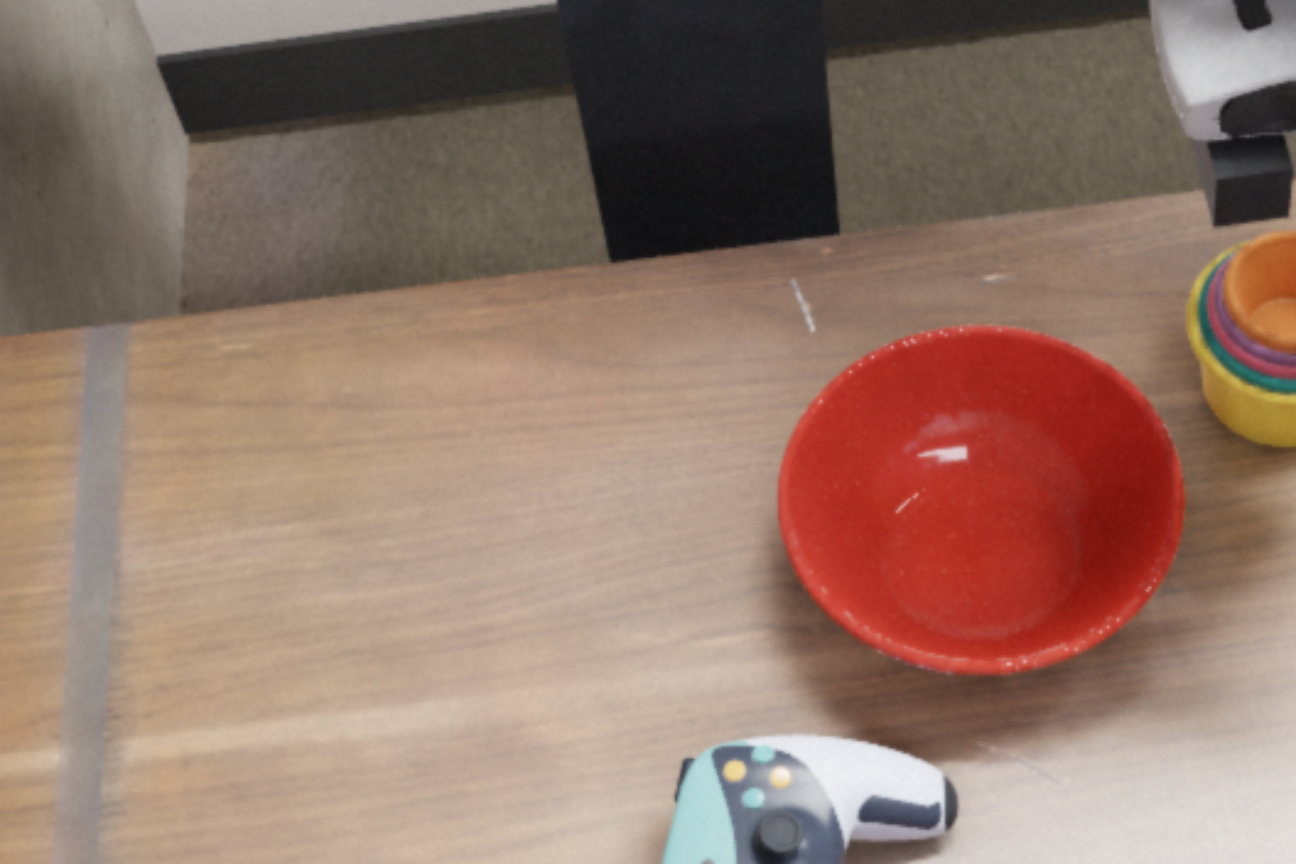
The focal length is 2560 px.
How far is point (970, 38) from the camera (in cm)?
242.7
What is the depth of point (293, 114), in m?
2.384
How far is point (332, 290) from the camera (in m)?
2.302
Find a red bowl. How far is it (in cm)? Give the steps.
Position in the image: (1002, 558)
Edge pixels: (778, 499), (1185, 499)
Apparent size = 1185 - 778 = 407 px
Actual size ≈ 16.3 cm
Distance = focal length · actual size / apparent size = 2560 · 16.3 / 407 = 102.5 cm
